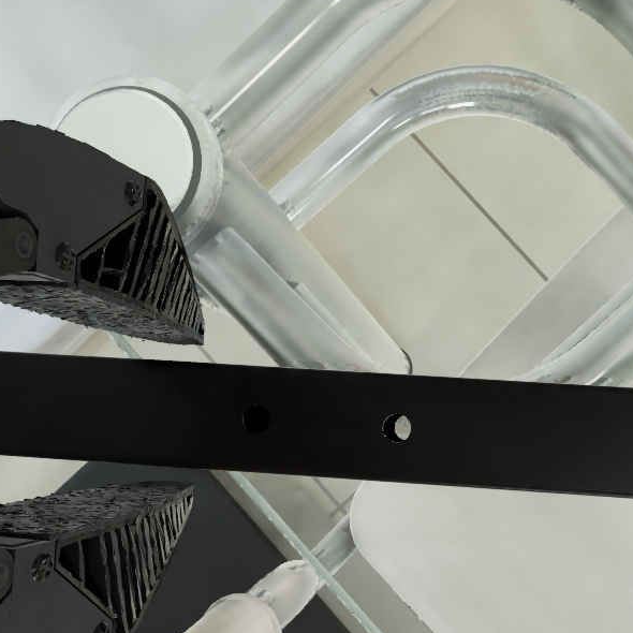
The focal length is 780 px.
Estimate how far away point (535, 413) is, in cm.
17.7
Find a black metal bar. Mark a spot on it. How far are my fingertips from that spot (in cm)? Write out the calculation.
Where the fingertips would meet: at (183, 413), depth ≈ 20.1 cm
Black metal bar: at (168, 424), depth ≈ 18.4 cm
Ahead = object depth - fingertip depth = 18.4 - 20.1 = -1.7 cm
Right of the fingertips ≈ 0.2 cm
Down from the fingertips ≈ 0.2 cm
Total distance = sqrt(ahead^2 + right^2 + down^2) = sqrt((-1.7)^2 + 0.2^2 + 0.2^2) = 1.7 cm
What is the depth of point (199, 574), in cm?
68.3
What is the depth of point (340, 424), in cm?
18.0
